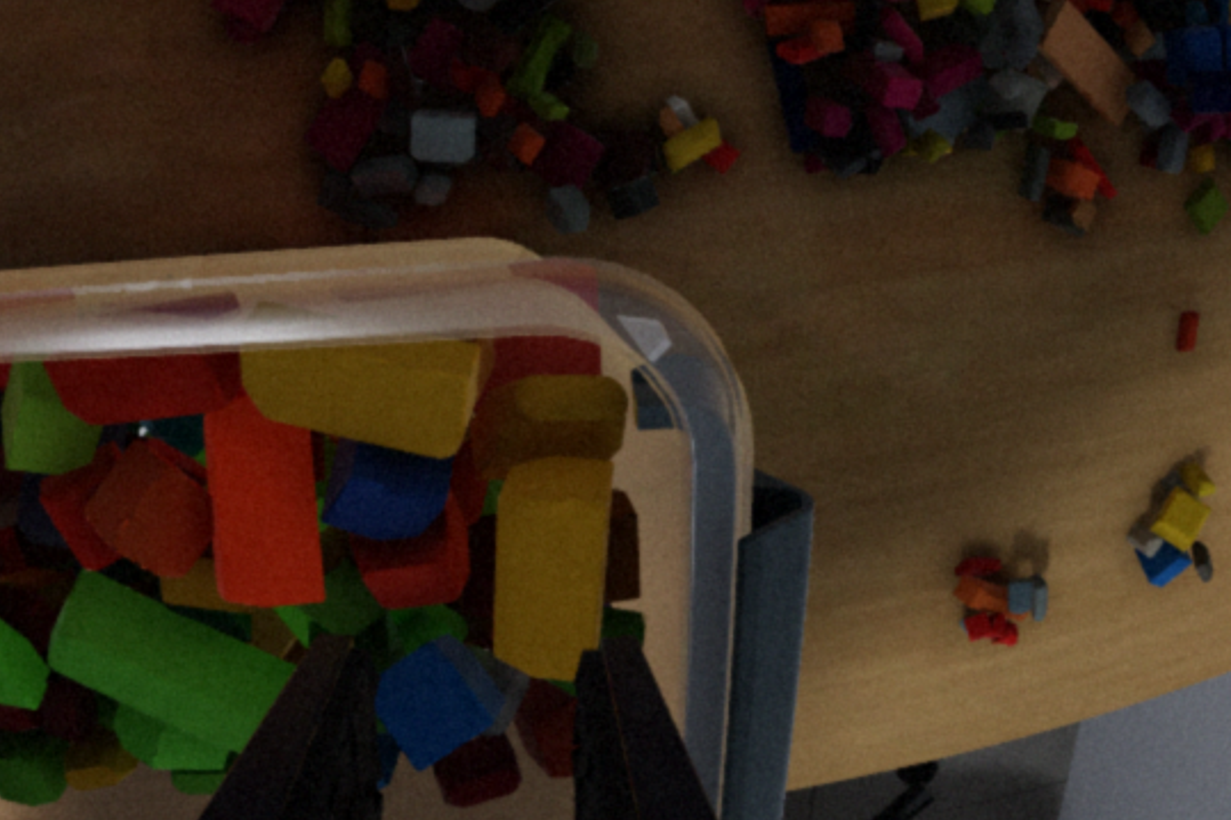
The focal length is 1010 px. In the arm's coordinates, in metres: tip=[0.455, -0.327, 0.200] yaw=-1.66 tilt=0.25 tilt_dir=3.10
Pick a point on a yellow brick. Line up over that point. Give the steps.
Yellow brick: pixel (549, 528)
Going straight down, the gripper lands at: (490, 372)
Error right in the image ≈ 0.010 m
Error up in the image ≈ -0.016 m
Image right, in the arm's axes = (cos(yaw), sin(yaw)) = (cos(-1.66), sin(-1.66)) = (-0.089, -0.996)
Image up, in the arm's axes = (-sin(yaw), cos(yaw)) = (0.996, -0.089)
Move = error right × image right + error up × image up = 0.010 × (-0.089, -0.996) + (-0.016) × (0.996, -0.089) = (-0.017, -0.009) m
Goal = tip + move = (0.455, -0.327) + (-0.017, -0.009) = (0.438, -0.336) m
Length of the move = √((-0.017)² + (-0.009)²) = 0.019 m
Already lined up (within 0.02 m)? 0.019 < 0.02, so yes
